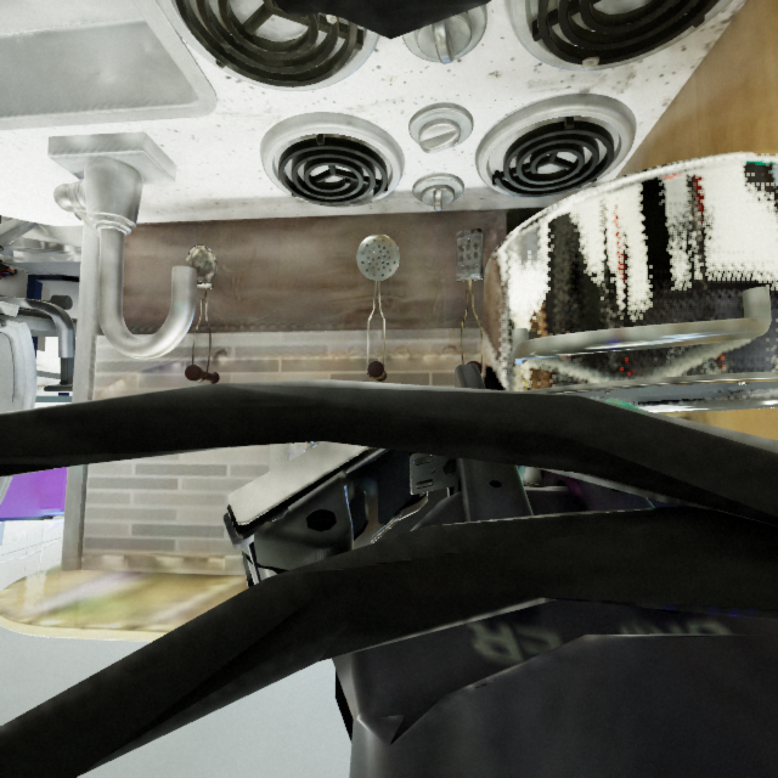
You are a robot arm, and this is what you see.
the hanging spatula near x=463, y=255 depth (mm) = 449
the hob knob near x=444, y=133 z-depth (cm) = 36.5
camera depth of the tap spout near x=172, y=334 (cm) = 37.2
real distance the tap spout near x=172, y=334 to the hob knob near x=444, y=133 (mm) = 282
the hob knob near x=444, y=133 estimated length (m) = 0.035
